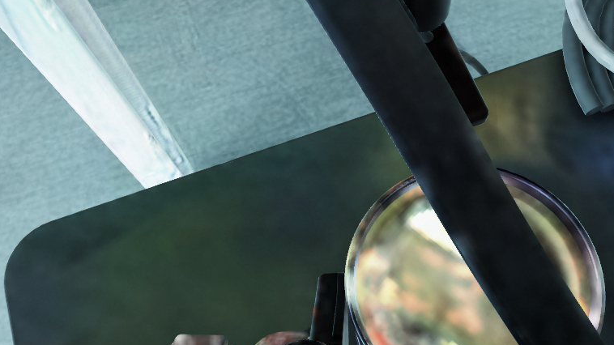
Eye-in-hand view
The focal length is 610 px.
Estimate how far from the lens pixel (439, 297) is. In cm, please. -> 14.0 cm.
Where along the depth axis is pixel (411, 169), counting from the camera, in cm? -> 10.5 cm.
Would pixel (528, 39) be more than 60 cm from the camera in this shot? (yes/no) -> Yes.
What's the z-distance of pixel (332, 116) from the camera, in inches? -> 41.3 in.
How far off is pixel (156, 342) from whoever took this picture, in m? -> 0.192 m.
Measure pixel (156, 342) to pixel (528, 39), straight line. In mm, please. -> 1033 mm.
